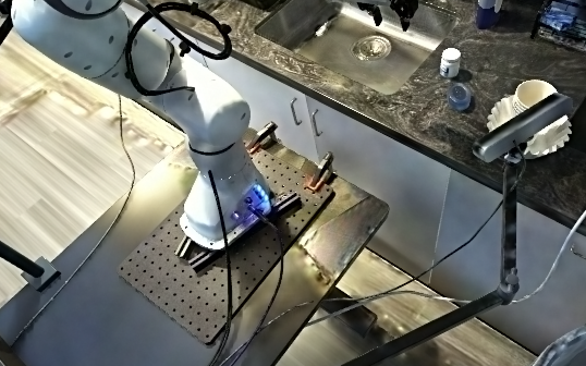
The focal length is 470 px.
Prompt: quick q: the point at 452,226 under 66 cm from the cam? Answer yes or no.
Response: no

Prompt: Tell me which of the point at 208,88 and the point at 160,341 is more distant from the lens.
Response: the point at 160,341

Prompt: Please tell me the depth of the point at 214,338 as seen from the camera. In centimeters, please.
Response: about 98.9 cm

